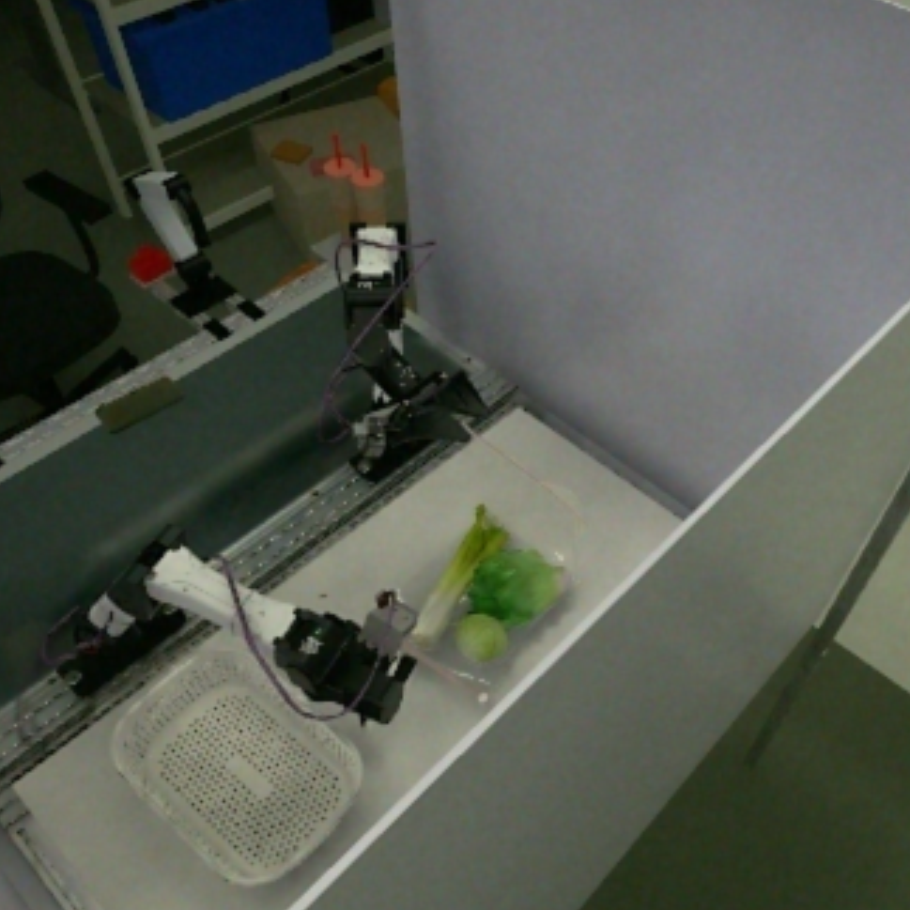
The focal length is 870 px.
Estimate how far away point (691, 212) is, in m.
1.263
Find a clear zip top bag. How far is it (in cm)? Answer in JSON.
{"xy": [545, 522], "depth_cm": 151.4}
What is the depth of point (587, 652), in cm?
47.7
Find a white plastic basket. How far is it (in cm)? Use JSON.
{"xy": [207, 700], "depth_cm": 138.9}
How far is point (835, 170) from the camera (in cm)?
107.1
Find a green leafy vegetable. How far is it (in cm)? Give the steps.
Position in the image: (514, 573)
Endpoints: (473, 573), (554, 600)
Span in the image = √((554 - 473)² + (600 - 573)²) = 85 px
Physical span ≈ 14.4 cm
Depth = focal length × physical span / span in the image = 870 × 14.4 / 85 = 147.4 cm
